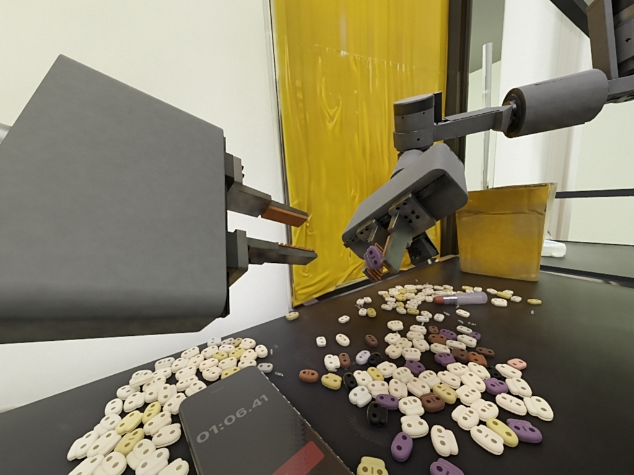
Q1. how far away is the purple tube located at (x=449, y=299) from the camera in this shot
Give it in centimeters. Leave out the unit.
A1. 38.3

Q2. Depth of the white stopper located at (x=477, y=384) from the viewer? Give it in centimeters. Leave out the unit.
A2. 22.2

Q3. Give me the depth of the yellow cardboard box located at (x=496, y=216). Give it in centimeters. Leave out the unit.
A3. 47.6

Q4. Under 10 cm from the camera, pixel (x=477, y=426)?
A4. No.

